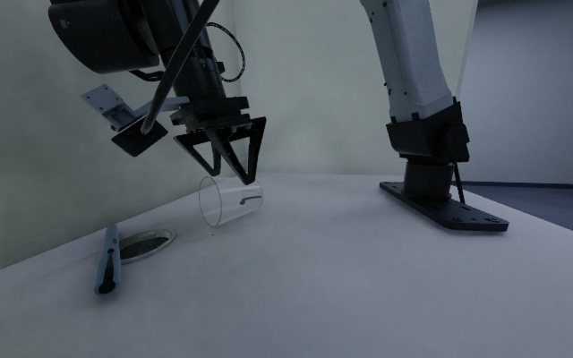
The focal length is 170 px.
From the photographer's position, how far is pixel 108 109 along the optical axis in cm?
13.6

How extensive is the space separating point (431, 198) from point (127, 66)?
44.2 centimetres

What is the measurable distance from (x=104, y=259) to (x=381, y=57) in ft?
1.307

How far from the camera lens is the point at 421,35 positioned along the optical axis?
0.207m

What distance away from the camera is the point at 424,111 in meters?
0.224

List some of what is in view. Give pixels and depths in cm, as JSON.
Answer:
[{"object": "clear cup", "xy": [215, 200], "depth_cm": 27.0}, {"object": "blue pen", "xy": [108, 241], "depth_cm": 17.9}, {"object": "beige cable hole grommet", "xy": [146, 234], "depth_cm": 22.2}]

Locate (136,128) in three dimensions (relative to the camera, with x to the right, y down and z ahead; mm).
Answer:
(-130, -44, 144)

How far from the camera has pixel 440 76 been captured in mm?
222

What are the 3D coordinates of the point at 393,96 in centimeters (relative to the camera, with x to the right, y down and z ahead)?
(16.1, -12.5, 25.2)

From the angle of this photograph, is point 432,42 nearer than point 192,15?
No

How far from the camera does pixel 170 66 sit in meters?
0.085

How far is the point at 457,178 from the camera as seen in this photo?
0.866 ft

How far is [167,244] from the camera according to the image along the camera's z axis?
0.637 ft

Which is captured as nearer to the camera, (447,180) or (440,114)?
(440,114)

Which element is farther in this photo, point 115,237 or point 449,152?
point 449,152

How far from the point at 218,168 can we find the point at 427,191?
1.125 feet

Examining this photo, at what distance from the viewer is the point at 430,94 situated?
0.222 meters

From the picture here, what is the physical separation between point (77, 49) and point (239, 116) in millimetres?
163
